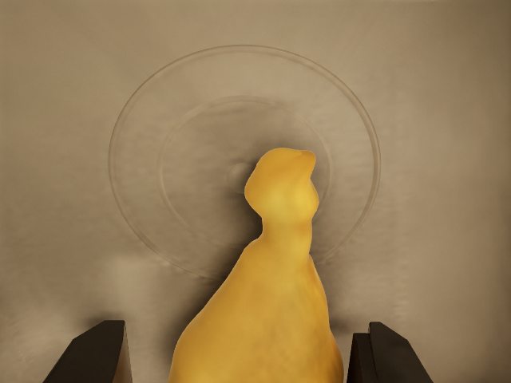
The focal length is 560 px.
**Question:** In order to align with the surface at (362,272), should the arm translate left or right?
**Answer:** Right.

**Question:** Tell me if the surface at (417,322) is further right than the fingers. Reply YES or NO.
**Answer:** YES.

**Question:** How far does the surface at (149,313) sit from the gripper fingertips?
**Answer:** ~2.9 centimetres.

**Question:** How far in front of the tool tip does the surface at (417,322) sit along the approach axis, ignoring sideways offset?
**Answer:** ~1.4 centimetres.

